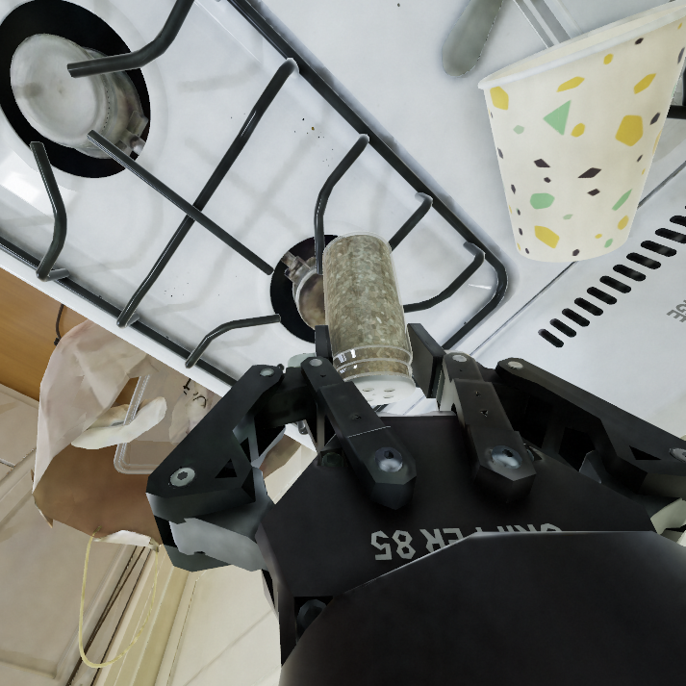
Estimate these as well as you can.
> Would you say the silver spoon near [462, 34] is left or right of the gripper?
Right.
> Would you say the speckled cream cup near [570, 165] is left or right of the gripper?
Right.
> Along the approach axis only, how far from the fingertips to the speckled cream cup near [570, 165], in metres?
0.029 m.
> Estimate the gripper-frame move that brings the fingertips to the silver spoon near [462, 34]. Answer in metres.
Right by 0.064 m, then up by 0.160 m, then forward by 0.088 m.
